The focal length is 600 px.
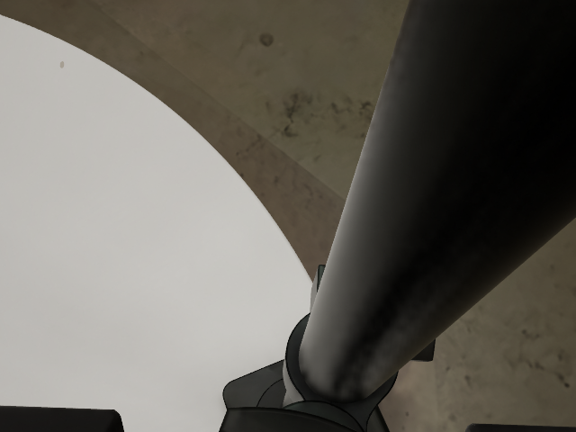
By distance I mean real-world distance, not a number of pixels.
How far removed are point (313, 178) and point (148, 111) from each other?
80.6cm

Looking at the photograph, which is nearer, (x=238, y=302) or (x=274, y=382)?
(x=274, y=382)

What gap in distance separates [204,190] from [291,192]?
2.635 ft

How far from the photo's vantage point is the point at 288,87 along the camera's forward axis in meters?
1.335

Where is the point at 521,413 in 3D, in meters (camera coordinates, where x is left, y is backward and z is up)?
(-0.416, -1.052, -0.352)

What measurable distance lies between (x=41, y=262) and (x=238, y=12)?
45.31 inches

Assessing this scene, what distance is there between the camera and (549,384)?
1076 millimetres

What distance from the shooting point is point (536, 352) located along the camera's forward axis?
110.1cm

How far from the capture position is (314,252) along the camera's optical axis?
116.7cm

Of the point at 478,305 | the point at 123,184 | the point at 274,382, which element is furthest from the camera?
the point at 478,305

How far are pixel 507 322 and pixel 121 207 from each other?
911 mm

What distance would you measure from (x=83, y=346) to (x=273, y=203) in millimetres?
849

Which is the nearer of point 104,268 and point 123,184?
point 104,268

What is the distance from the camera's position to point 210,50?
4.490 ft

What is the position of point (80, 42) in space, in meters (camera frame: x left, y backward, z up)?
(0.466, -1.360, 0.390)

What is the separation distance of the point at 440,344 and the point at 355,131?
482mm

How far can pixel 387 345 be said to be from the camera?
0.111 meters

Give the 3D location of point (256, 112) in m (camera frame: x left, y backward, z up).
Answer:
(0.067, -1.303, 0.226)

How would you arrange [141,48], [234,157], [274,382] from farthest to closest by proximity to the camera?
[141,48], [234,157], [274,382]

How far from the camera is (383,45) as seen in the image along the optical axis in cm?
140.1

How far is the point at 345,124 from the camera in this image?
4.264 ft

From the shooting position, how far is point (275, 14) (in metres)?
1.425
